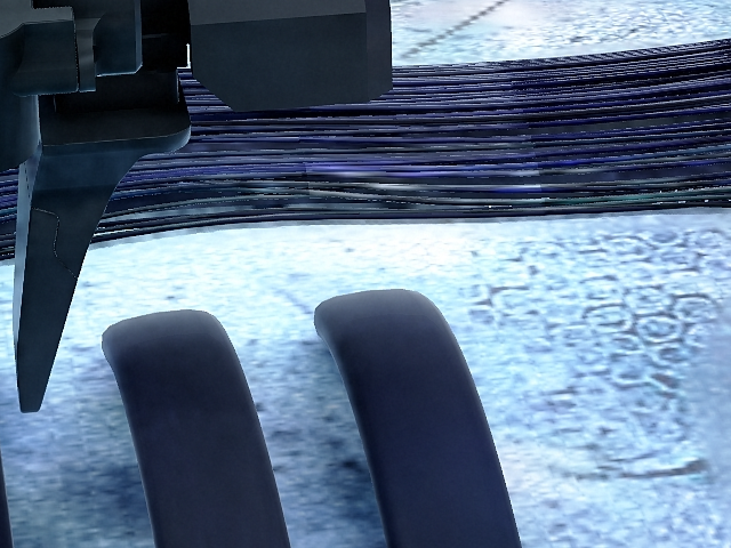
1. For the dark sleeve at (423,474) and the black wire at (464,119), which is farther from the camera?
Options: the black wire | the dark sleeve
the black wire
2. distance camera the wire sheaf at (264,162)
Options: 372mm | 789mm
789mm
3. Is it more than 1000mm from the camera to point (201,373)?
Options: No | Yes
No
4. I need to know if point (663,80) is closer than 1800mm to the camera.
Options: No | Yes
Yes
5. If you measured straight from the black wire at (464,119) to the wire sheaf at (264,162) with a ruler, what would you get?
Options: 49mm | 33mm
49mm
